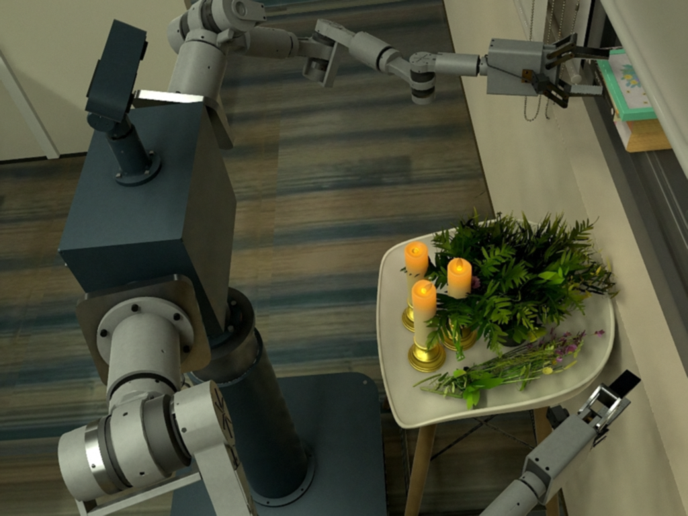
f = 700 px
Estimate the extra distance from the camera to the spot at <73, 350> compared with the green fern plant at <512, 325>.
Options: 1.14 m | 1.83 m
Answer: 1.14 m
What is the range offset of the spot at <462, 144> behind the candle at <455, 290>?
Options: 0.77 m | 1.59 m
Answer: 1.59 m
If I'm looking through this camera, how far away is the spot at <606, 398>?
Options: 0.40 m | 0.62 m | 0.96 m
Answer: 0.96 m
Work out how far the candle at <455, 290> is from the green fern plant at <512, 325>.
Options: 0.19 m | 0.08 m | 0.13 m
Answer: 0.13 m
What's the depth to the spot at <506, 421>?
Options: 1.07 m | 2.04 m | 3.89 m
Answer: 2.04 m
